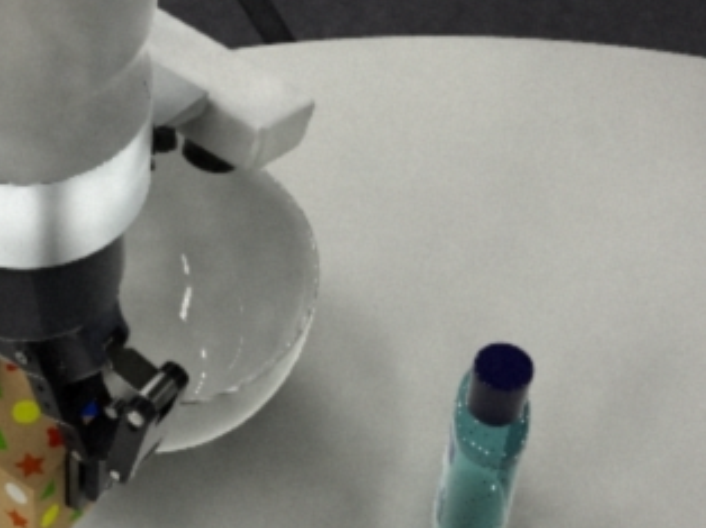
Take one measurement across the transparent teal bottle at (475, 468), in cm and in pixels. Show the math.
Physical span: about 3.2 cm
Edge pixels: (443, 461), (516, 477)
Span in the image = sqrt((516 - 443)^2 + (477 - 461)^2) = 75 px
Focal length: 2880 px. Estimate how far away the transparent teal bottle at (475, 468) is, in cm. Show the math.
Depth = focal length * physical span / span in the image = 2880 * 3.2 / 75 = 122.9 cm
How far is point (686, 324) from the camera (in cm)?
131.5
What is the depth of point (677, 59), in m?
1.41
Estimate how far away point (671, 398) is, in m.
1.29
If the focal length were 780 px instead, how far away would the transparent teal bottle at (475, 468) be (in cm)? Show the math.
Depth = focal length * physical span / span in the image = 780 * 3.2 / 75 = 33.3 cm
